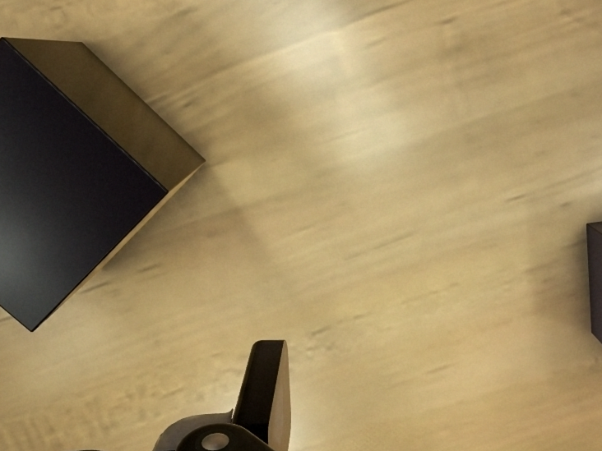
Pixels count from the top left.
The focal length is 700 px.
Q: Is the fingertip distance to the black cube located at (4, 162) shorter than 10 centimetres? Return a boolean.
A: False
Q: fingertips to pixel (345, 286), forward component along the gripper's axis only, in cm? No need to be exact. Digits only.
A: 13
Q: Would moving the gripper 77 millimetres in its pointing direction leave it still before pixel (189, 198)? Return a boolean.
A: True
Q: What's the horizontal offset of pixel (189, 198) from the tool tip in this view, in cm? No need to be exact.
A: left: 9
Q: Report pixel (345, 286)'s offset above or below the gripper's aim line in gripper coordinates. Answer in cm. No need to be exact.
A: down: 3
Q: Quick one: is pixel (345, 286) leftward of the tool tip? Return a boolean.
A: True
